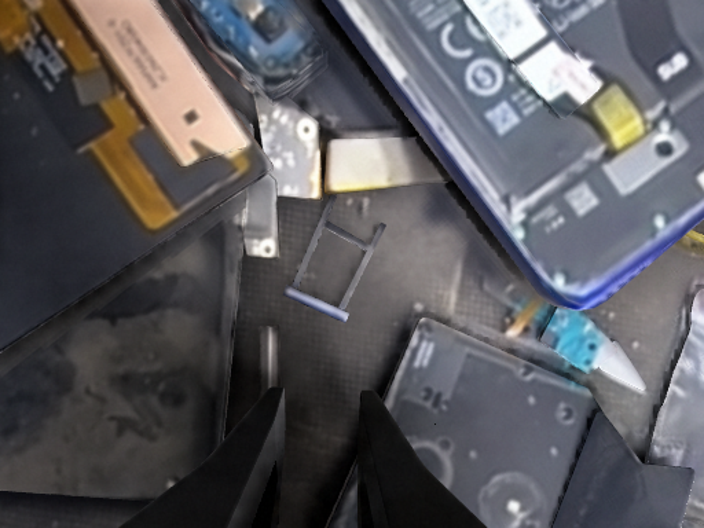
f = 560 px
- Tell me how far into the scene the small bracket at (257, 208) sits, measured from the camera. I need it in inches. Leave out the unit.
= 5.0
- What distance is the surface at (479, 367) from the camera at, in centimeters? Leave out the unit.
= 12.7
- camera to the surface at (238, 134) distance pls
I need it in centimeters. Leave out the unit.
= 11.8
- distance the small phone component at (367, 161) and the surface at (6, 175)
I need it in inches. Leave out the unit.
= 3.0
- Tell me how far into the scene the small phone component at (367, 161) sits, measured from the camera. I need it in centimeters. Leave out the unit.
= 13.0
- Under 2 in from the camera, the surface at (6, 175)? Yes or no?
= No.
